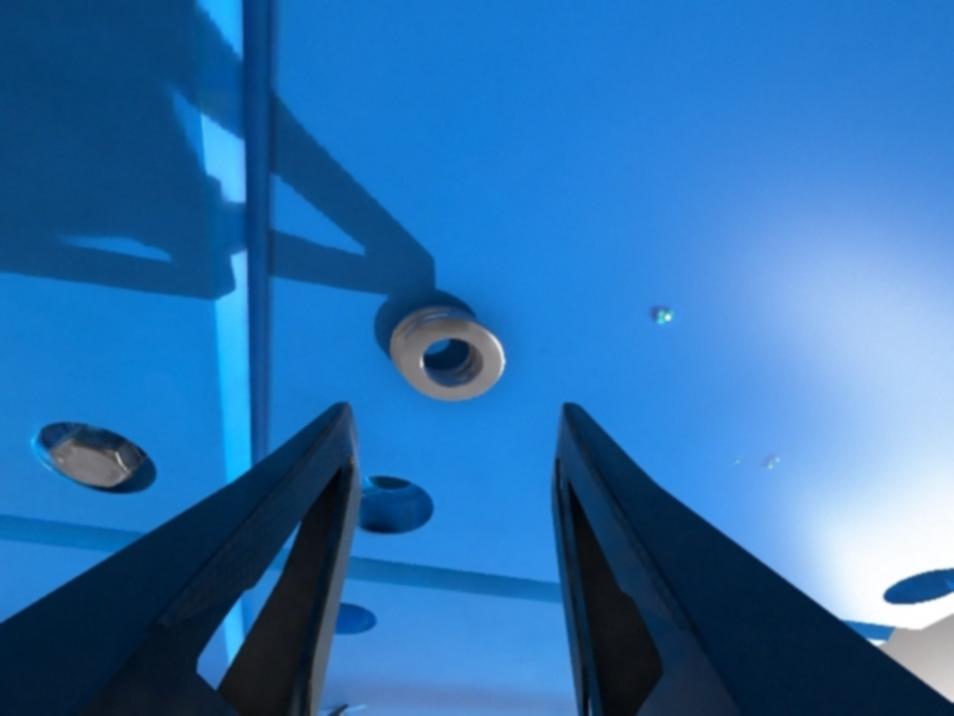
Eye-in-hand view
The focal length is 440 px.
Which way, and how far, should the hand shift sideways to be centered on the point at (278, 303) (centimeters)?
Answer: Should be 5.1 cm to the left.
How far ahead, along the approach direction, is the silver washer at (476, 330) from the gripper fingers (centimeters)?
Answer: 2.7 cm or so.
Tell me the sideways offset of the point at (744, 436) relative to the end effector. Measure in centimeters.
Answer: From here, 10.3 cm to the right.
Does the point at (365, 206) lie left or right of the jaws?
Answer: Left, that's it.
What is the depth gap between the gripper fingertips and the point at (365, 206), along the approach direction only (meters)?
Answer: 0.036 m ahead.
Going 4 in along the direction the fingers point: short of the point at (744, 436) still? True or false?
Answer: False
